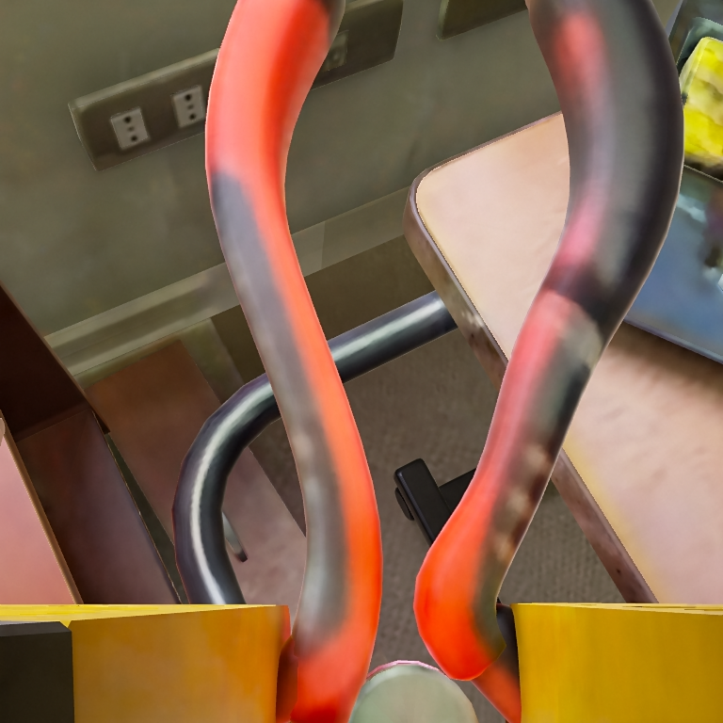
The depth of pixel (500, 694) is 8.1 centimeters.
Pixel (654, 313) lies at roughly 21.4 centimeters from the camera.
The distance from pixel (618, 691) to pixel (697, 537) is 17.5 centimeters.
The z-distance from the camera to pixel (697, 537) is 21.2 centimeters.
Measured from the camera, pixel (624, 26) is 9.8 centimeters away.
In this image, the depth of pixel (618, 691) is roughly 5.3 centimeters.
